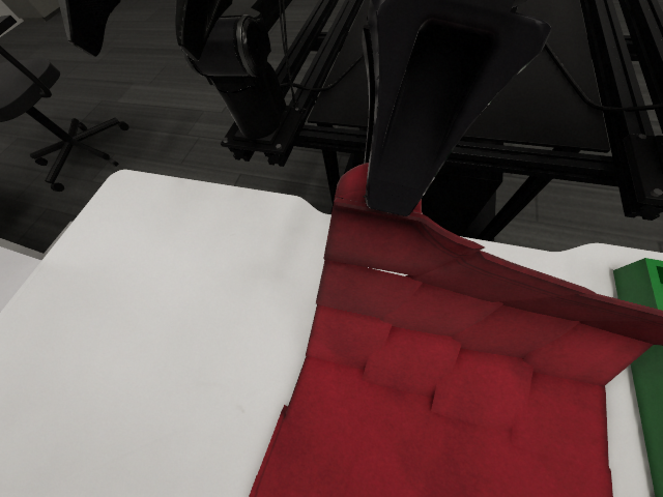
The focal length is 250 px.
Distance of the spot at (581, 122) from the lens, in m?
=> 0.405
Work out which of the spot at (422, 247) and the spot at (561, 443) is closer to the camera.
=> spot at (422, 247)
nearer the camera? the spot at (500, 63) or the spot at (373, 433)
=> spot at (500, 63)
If I'm looking through this camera, how far away is the spot at (514, 178), in m?
=> 1.248
What's the depth of the spot at (480, 181) in this frame, in m?
=> 0.651
how far the spot at (480, 181) from the spot at (422, 247)
Answer in m.
=> 0.627
